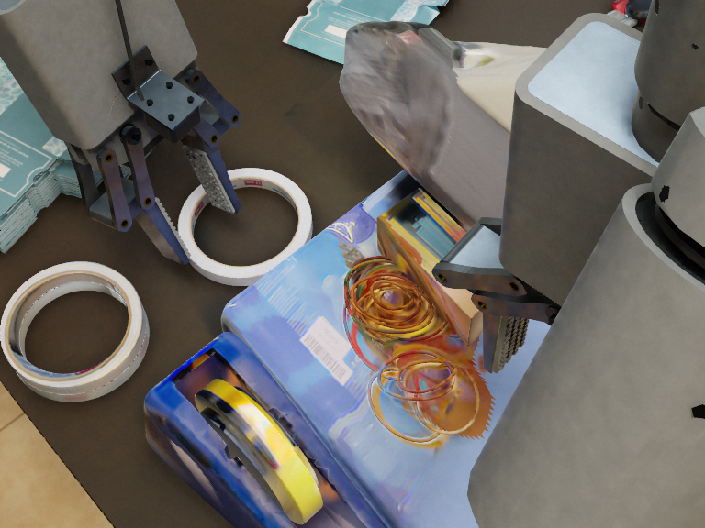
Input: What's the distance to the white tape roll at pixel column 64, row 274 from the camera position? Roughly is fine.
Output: 0.70 meters
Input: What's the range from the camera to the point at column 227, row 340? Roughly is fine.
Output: 0.59 meters
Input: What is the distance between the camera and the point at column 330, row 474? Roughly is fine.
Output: 0.56 meters
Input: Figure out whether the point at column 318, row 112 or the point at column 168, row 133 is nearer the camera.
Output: the point at column 168, row 133
